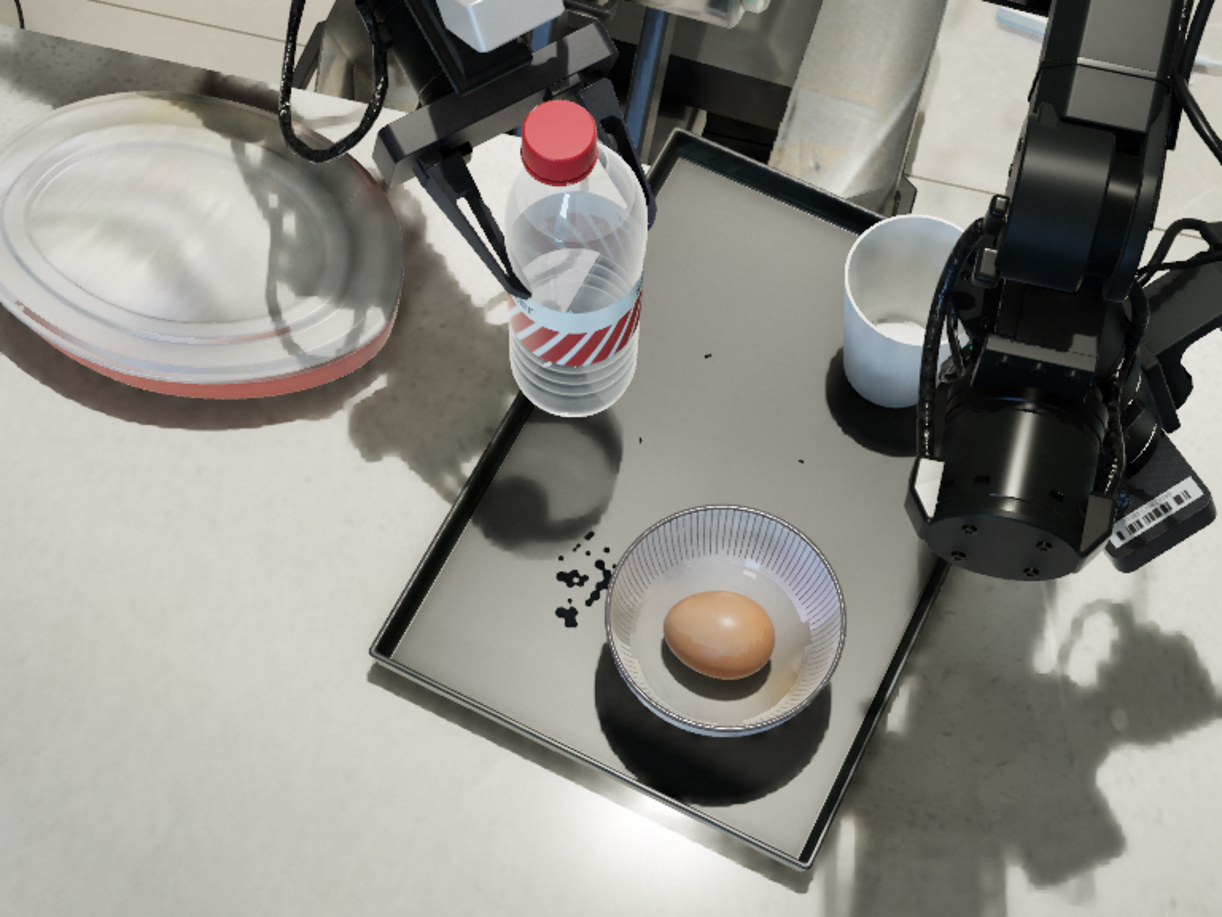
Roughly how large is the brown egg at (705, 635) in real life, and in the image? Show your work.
Real span ≈ 5.4 cm
Opposite edges: (663, 635), (774, 635)
Span in pixels = 774 - 663 = 111 px
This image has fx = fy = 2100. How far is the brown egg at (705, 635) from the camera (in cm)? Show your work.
Distance = focal length * real span / span in pixels = 2100 * 5.4 / 111 = 102.2 cm
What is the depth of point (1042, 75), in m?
0.719
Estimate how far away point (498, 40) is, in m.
0.868
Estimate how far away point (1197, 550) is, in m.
1.105
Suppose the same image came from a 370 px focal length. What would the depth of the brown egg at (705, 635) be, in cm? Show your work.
Distance = focal length * real span / span in pixels = 370 * 5.4 / 111 = 18.0 cm
